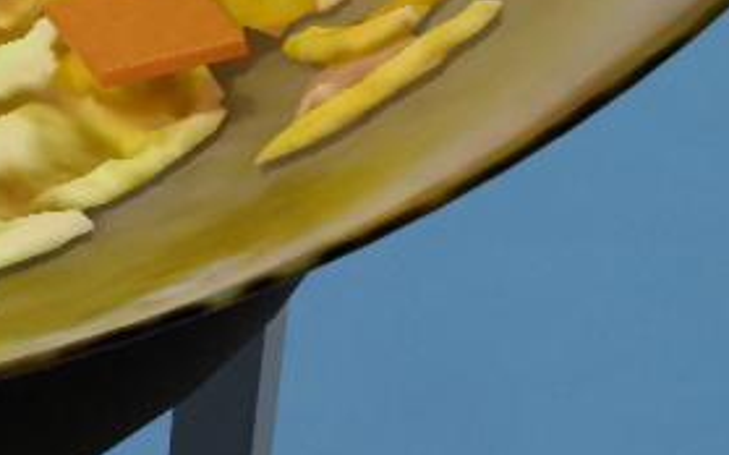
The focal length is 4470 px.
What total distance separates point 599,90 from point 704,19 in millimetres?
26

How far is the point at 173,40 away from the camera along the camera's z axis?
1.000 meters

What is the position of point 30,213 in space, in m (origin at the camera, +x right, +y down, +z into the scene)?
(-0.073, -0.003, 0.980)

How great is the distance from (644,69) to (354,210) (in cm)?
8.1

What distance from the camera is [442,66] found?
38.08 inches

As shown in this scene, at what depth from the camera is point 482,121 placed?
2.972ft

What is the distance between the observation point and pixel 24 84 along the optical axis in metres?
1.014

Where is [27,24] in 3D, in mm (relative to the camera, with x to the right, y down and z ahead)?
(-78, -47, 1035)

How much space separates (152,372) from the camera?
104.8cm

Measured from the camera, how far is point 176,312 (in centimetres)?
79.4

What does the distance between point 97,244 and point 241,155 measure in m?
0.040

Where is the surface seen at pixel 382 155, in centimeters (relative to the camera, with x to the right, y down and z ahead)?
(0.4, -1.5, 93.3)

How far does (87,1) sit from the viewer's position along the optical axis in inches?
39.97

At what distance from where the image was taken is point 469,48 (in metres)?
0.967

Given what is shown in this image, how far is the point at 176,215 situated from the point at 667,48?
0.531 ft

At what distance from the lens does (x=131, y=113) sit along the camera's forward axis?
3.300 ft
